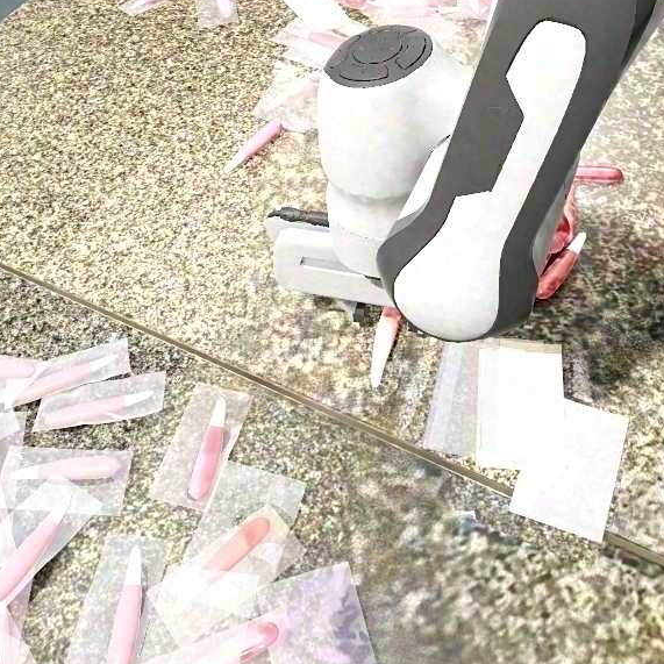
Please tell me the depth of the plastic bag @ (x=525, y=412) as seen from the camera. Use millimeters. 640 millimeters
Which is nearer in depth, the point at (x=480, y=111) or the point at (x=218, y=27)? the point at (x=480, y=111)
I need to know which is nearer the camera, the point at (x=88, y=159) or the point at (x=550, y=637). the point at (x=550, y=637)
